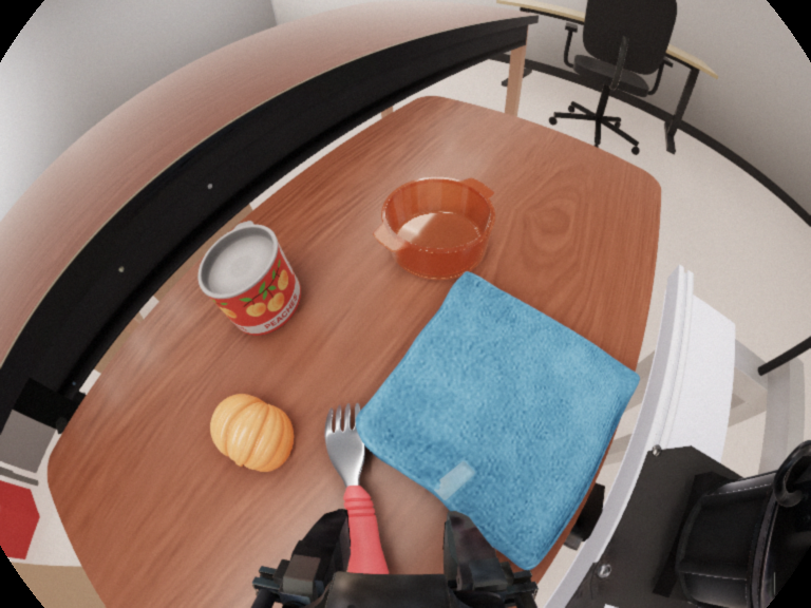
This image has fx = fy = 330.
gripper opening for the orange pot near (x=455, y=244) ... 8.5 centimetres
